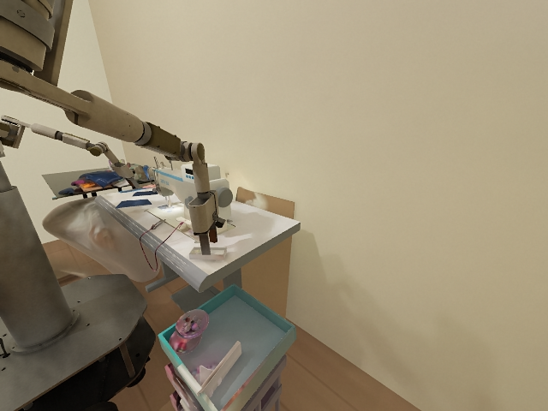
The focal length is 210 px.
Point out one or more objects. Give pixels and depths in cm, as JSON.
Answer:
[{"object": "teal tray", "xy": [212, 340], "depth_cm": 67.0}]

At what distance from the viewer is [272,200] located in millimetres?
1122

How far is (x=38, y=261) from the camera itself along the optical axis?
728 mm

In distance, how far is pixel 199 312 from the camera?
71.2 cm

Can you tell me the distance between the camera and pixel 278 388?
2.620 feet

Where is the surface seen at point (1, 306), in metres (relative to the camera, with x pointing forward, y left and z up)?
(0.684, 0.902, -0.333)

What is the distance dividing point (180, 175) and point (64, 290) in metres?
0.867

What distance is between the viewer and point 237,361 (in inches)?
23.96

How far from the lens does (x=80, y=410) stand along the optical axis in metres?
0.754

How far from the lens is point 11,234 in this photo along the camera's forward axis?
653 millimetres

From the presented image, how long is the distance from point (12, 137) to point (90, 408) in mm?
1307

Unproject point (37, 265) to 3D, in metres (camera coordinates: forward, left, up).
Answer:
(0.722, 0.827, -0.211)

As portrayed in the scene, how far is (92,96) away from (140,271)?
1577mm

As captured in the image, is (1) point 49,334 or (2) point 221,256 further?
(1) point 49,334

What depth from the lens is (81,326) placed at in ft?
2.760

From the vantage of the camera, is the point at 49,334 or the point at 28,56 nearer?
the point at 28,56

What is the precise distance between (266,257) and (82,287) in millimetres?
954

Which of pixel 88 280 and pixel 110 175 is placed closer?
pixel 88 280
